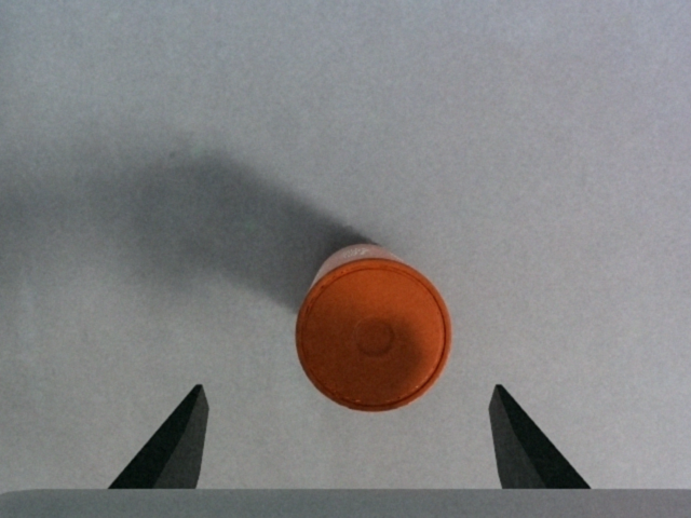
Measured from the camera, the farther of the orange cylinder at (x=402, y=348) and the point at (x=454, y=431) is the point at (x=454, y=431).
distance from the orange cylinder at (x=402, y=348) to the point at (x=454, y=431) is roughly 10.7 centimeters
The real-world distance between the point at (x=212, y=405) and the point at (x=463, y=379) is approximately 11.8 centimeters.
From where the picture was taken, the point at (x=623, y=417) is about 23.0 centimeters away.
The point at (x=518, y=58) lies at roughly 21.6 centimeters from the camera.
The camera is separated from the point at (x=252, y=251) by 22.3 centimeters.
